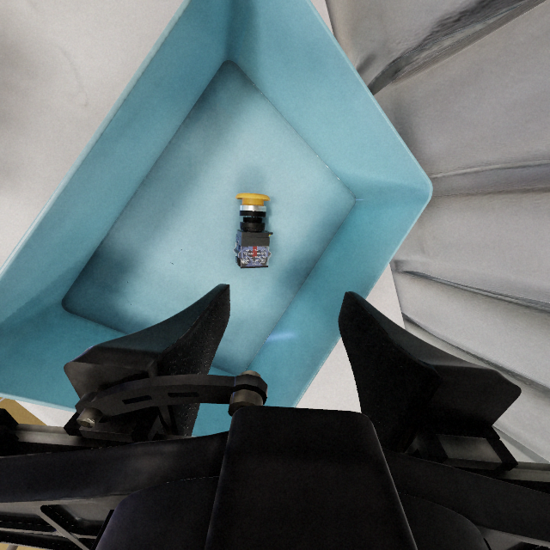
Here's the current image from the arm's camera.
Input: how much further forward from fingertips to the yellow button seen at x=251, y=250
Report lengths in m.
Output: 0.115
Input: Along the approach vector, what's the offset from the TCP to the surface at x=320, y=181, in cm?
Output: 20.2
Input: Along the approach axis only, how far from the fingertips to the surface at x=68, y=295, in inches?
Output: 2.5
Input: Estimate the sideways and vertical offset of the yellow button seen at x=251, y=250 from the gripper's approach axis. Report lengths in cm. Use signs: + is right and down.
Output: [-3.8, 1.7]
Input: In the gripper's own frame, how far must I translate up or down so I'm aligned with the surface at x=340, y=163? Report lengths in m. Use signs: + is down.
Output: -0.065
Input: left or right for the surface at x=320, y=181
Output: right
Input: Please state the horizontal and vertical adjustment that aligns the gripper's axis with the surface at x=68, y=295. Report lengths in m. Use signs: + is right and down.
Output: [-0.211, 0.046]
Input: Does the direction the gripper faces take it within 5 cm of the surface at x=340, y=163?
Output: no
